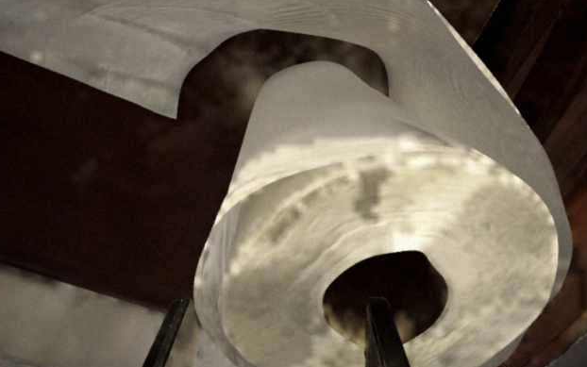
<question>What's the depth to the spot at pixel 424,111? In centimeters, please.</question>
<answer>25.8 cm</answer>
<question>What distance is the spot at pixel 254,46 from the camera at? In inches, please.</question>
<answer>13.8 in</answer>
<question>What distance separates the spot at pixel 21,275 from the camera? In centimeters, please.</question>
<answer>45.6 cm</answer>
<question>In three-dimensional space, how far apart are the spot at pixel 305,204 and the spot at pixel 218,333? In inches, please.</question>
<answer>2.8 in</answer>
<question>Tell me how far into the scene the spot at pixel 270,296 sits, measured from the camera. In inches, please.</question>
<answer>4.8 in</answer>
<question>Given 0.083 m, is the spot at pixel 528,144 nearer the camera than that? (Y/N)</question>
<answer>N</answer>
